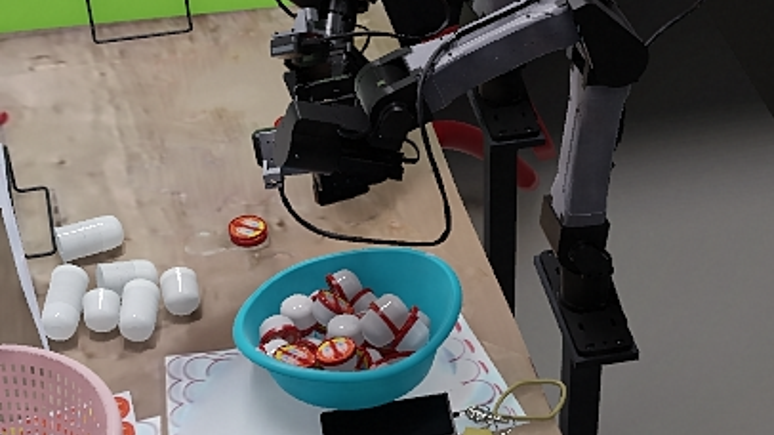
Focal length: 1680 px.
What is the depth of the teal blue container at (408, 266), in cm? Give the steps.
True size ≈ 25.5 cm
Opposite edges: (232, 329), (453, 329)
Size in pixels = 453 - 232 = 221 px
Distance = focal length * true size / size in pixels = 1680 * 25.5 / 221 = 193.8 cm
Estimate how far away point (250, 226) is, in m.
2.215
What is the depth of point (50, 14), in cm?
257.6
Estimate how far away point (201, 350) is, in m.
2.053
